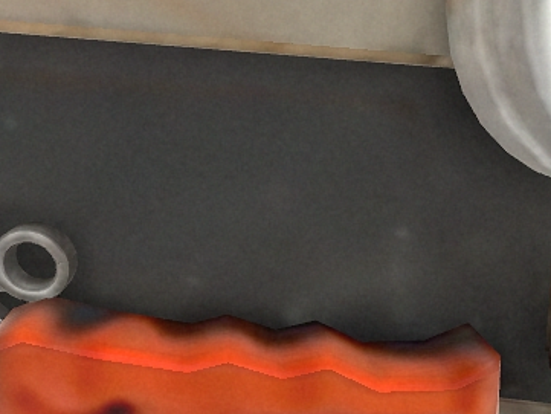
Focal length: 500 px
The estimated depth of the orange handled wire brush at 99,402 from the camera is 90 mm.
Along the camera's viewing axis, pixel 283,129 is 99 mm out.
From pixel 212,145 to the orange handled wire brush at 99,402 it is 54 mm.
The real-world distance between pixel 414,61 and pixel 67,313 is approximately 79 mm.
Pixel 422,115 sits 100 mm from the camera.
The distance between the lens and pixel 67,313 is 95 mm.
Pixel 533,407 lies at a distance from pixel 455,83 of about 67 mm.
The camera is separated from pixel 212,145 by 98 mm.
